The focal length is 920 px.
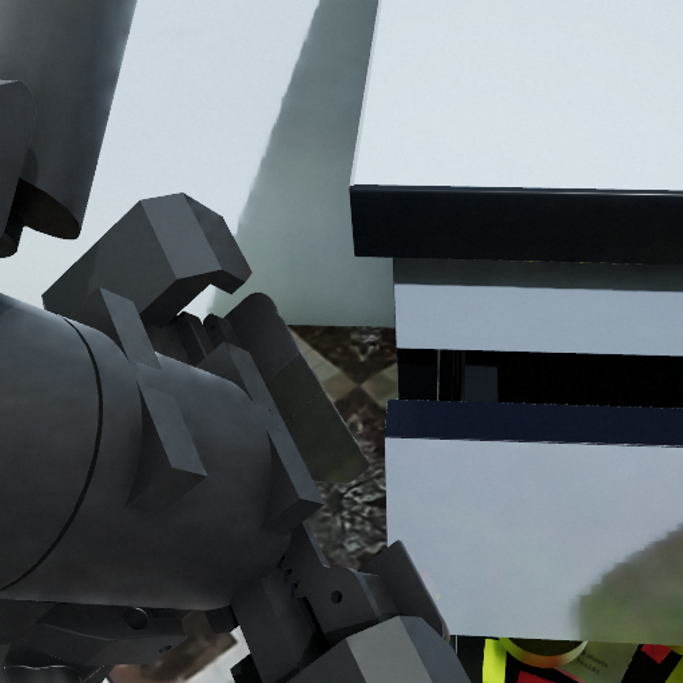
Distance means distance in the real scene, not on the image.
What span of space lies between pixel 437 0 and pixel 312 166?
0.54m

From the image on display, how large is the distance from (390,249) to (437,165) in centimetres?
2.6

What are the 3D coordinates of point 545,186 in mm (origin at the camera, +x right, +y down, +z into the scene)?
(53, -40, 235)

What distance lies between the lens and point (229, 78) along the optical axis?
0.78 meters

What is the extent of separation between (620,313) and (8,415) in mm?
195

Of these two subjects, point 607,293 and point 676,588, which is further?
point 676,588

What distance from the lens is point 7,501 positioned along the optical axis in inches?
6.15

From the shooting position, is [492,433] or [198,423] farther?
[492,433]

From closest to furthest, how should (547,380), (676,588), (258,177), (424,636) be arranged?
(424,636)
(676,588)
(547,380)
(258,177)

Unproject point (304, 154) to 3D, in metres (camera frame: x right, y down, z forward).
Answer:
(-0.033, -0.169, 0.830)

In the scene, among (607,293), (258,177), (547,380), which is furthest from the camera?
(258,177)

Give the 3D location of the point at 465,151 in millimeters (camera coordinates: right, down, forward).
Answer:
(34, -52, 247)

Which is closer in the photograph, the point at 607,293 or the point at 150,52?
the point at 607,293

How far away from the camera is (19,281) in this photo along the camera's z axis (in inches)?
38.72

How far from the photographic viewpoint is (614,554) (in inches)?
12.93

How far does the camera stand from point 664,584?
34.1 centimetres

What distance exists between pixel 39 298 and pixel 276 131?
0.35m

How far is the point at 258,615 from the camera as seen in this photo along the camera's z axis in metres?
0.21

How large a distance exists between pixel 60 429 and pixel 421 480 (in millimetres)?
165

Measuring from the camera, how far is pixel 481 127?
254mm

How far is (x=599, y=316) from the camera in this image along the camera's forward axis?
287 mm

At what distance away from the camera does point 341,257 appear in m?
0.91

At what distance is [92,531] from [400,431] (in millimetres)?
136
